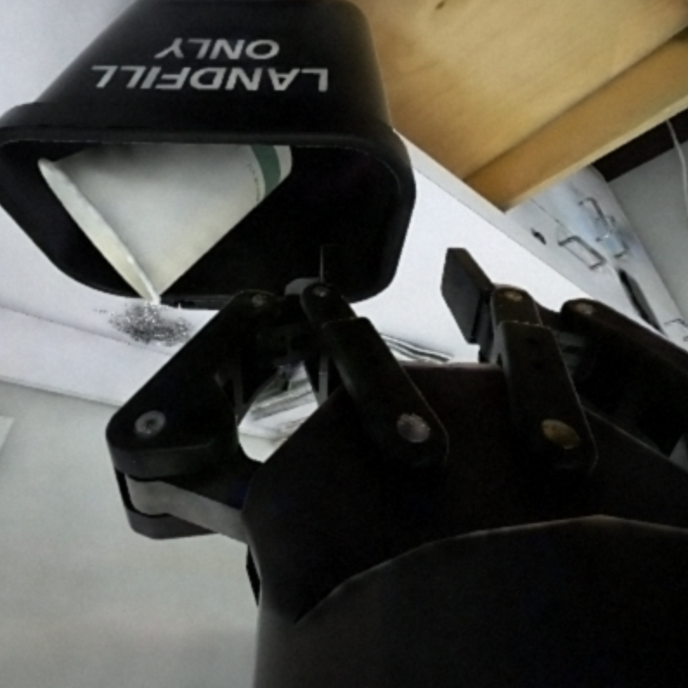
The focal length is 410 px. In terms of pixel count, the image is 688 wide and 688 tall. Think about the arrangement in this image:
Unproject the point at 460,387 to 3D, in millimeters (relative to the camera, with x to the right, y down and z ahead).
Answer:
(24, 5, 97)

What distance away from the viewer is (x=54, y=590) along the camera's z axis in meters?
0.62

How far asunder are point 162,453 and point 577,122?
549 millimetres

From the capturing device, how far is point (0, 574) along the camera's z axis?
1.899 ft

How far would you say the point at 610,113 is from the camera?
1.342ft

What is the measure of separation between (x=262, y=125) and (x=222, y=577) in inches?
31.20

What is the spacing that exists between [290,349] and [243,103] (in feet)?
0.35

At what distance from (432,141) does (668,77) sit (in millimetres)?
240

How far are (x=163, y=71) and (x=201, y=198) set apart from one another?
6.1cm

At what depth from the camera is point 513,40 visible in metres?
0.37

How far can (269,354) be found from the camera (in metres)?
0.12

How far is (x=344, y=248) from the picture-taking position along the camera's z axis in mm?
256

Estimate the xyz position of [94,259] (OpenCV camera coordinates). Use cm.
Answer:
(-15.5, -6.0, 22.7)

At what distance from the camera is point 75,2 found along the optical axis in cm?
20.2

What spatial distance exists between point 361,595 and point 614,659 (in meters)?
0.02

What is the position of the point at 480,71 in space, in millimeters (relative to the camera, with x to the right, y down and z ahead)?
(151, -322, 402)

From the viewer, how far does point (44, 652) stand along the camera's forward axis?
601 millimetres

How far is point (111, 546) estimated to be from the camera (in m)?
0.67
